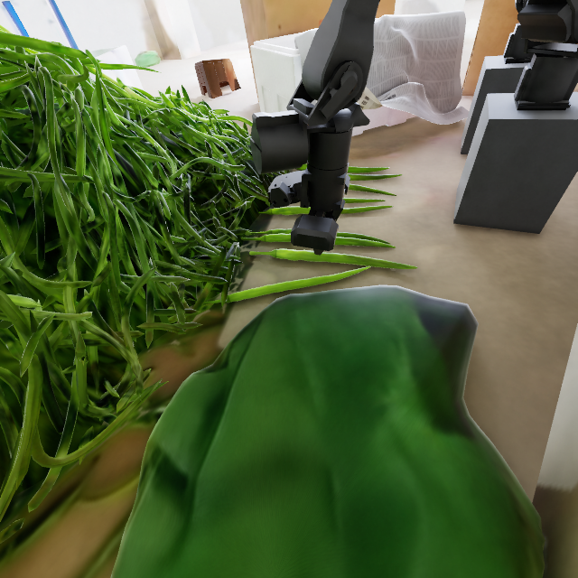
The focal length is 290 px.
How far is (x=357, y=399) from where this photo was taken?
0.27 m

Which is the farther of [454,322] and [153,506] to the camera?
[454,322]

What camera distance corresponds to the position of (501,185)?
495 mm

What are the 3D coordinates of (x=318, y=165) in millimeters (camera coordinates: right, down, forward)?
(39, -165, 387)

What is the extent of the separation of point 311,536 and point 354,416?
0.09 metres

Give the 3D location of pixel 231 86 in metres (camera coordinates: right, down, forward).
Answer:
(-0.322, -1.140, 1.628)

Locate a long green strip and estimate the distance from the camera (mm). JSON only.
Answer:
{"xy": [377, 264], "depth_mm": 504}

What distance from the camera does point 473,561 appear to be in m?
0.19

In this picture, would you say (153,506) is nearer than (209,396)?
Yes

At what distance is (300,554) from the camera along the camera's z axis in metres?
0.20

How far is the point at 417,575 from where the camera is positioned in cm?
18.4

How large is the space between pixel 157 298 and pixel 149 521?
268mm

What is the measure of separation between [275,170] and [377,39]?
69.7 centimetres

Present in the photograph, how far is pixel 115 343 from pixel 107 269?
10.0cm

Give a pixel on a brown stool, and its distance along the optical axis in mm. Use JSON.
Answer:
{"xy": [205, 72], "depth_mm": 1479}

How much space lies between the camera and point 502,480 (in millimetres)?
237

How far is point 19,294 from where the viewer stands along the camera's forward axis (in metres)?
0.31

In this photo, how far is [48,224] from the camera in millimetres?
360

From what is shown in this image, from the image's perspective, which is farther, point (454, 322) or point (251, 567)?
point (454, 322)
